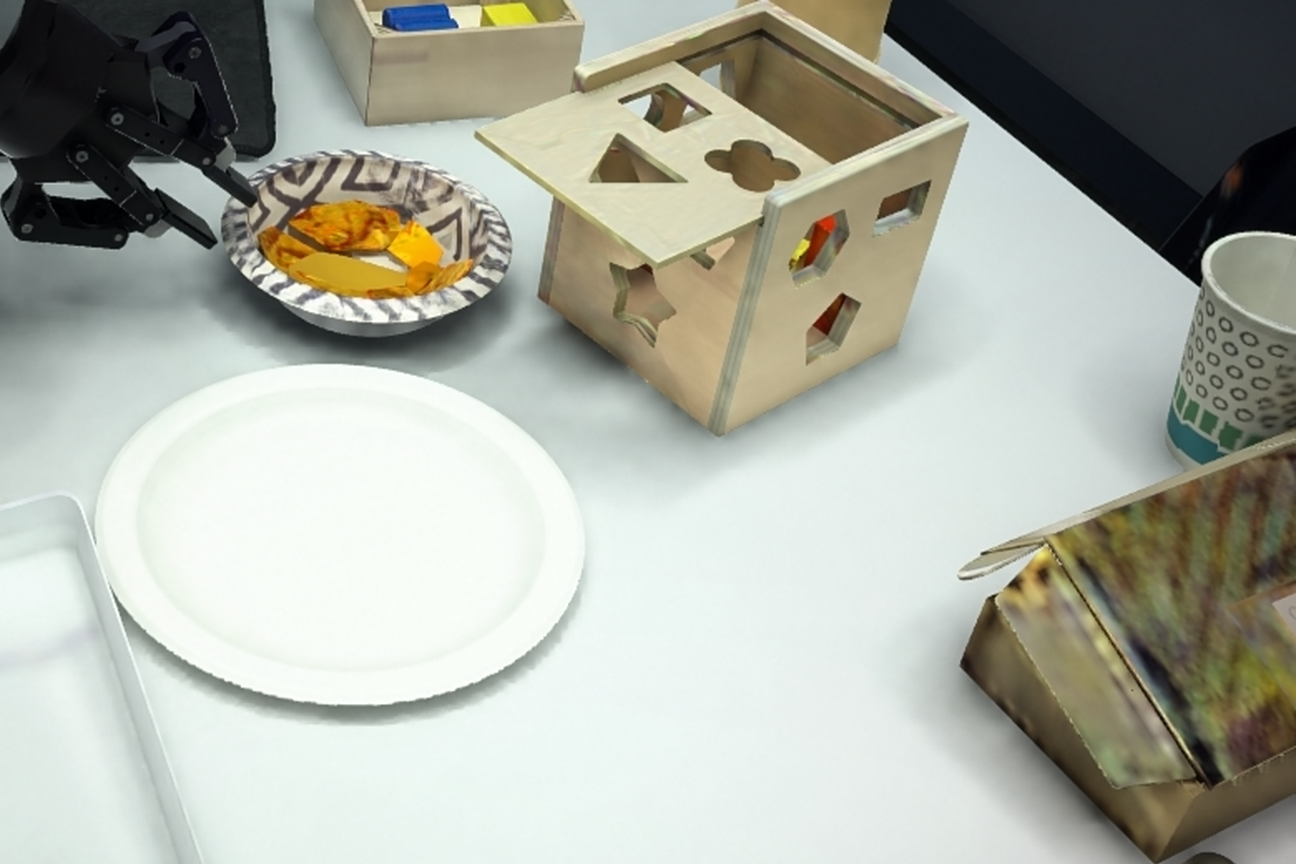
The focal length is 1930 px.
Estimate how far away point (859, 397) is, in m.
1.006
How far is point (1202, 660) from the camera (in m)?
0.795
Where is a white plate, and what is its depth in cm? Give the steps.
Pixel: (206, 534)
Opposite edges: (95, 535), (584, 535)
Apparent size = 584 − 95 = 489 px
Real size ≈ 22.1 cm
Depth = focal length × real size ÷ apparent size = 1930 × 22.1 ÷ 489 = 87.2 cm
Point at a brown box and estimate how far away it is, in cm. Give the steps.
Pixel: (1129, 605)
Opposite edges: (1109, 501), (1235, 824)
Apparent size = √((1235 − 1109)² + (824 − 501)²) = 347 px
Real size ≈ 14.3 cm
Depth = focal length × real size ÷ apparent size = 1930 × 14.3 ÷ 347 = 79.5 cm
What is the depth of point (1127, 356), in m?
1.057
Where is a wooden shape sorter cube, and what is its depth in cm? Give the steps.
Pixel: (589, 152)
Opposite edges: (546, 305), (935, 101)
Apparent size = √((935 − 546)² + (305 − 101)²) = 439 px
Real size ≈ 22.3 cm
Depth = focal length × real size ÷ apparent size = 1930 × 22.3 ÷ 439 = 98.0 cm
